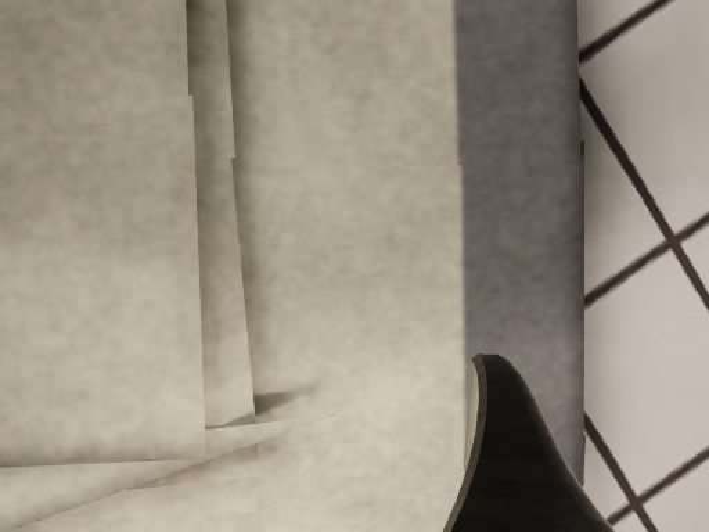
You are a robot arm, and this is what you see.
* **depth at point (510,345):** 164 millimeters.
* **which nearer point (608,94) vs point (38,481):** Point (38,481).
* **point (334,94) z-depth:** 156 millimeters.
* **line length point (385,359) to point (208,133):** 58 millimeters.
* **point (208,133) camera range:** 149 millimeters.
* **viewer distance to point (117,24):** 142 millimeters.
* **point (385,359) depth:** 161 millimeters.
